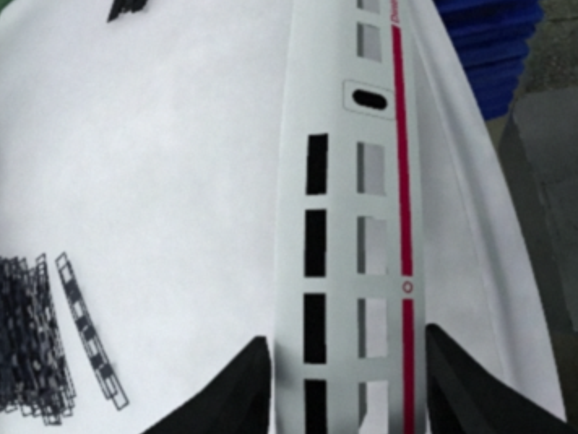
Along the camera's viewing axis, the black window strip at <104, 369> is 7.0 in out.
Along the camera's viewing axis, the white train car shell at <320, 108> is 4.5 in out.
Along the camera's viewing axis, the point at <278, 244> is 4.5 in out.
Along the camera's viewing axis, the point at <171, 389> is 6.6 in out.
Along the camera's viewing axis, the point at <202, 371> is 6.5 in out.
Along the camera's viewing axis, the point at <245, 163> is 7.1 in out.
